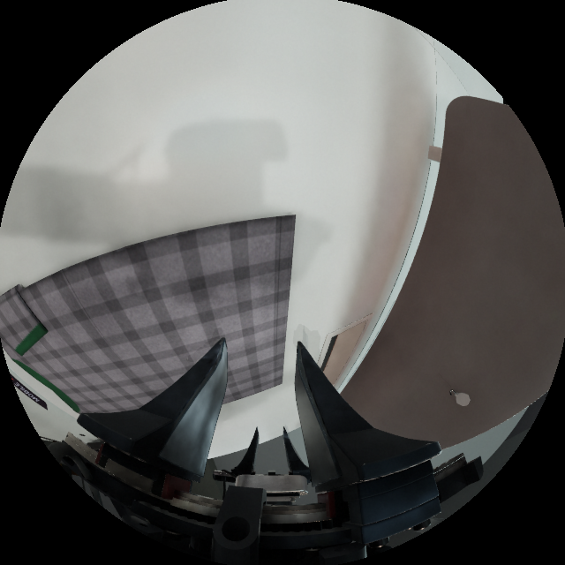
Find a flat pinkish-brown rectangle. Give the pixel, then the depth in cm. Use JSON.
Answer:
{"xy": [345, 346], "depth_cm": 38.8}

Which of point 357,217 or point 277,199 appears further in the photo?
point 357,217

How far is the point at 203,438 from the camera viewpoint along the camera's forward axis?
0.06 metres

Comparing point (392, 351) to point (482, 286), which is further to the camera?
point (392, 351)

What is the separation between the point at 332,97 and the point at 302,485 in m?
0.37

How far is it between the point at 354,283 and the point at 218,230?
0.663 ft

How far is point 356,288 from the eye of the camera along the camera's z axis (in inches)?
10.94

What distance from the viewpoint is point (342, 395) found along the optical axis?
23.05 inches

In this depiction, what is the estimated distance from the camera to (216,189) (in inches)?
4.93

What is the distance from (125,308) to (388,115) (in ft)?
1.05

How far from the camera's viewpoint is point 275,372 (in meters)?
0.31

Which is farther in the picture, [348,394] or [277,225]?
[348,394]

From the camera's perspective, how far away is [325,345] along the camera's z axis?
0.34 m

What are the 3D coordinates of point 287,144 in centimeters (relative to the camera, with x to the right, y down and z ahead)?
(0.4, -10.5, 12.6)

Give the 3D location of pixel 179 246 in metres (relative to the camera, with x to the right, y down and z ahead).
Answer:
(-0.076, -0.026, 0.132)

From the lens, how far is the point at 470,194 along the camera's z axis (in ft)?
0.50

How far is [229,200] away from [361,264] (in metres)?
0.19

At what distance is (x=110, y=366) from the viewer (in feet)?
0.51
